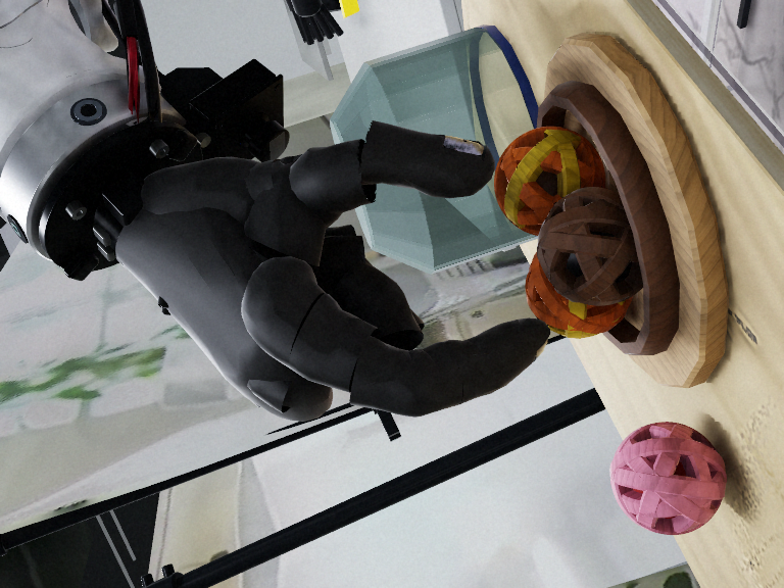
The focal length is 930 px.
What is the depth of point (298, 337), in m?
0.309
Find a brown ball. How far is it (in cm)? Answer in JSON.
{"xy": [601, 244], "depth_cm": 30.8}
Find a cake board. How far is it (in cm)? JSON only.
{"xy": [676, 281], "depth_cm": 30.7}
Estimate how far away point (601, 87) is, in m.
0.319
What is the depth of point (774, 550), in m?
0.331
